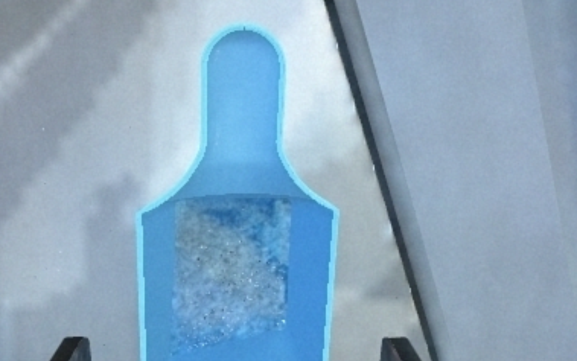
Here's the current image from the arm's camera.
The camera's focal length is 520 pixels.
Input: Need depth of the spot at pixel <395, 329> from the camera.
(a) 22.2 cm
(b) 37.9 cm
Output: (a)
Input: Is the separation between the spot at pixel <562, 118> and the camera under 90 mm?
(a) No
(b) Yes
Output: (a)
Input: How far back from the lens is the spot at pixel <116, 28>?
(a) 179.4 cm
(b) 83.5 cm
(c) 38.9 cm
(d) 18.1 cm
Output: (d)
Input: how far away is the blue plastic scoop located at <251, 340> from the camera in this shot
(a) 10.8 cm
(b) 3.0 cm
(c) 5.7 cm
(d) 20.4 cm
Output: (d)
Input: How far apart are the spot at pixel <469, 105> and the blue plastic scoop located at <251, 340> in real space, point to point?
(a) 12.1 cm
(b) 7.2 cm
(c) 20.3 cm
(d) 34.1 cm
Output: (a)
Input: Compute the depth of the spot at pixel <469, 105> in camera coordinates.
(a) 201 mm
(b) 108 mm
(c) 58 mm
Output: (a)
